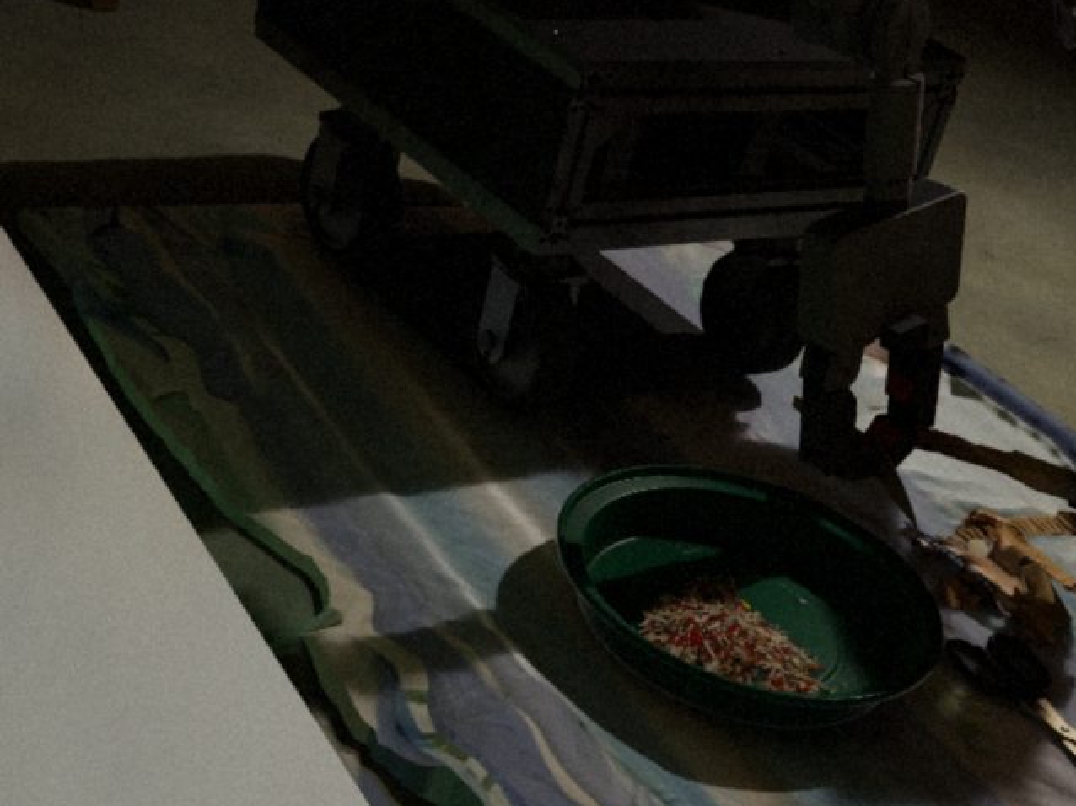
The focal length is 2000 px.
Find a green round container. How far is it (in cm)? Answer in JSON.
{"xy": [791, 547], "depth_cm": 193.3}
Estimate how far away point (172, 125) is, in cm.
243.0
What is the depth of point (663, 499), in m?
1.901
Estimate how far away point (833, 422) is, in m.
1.883
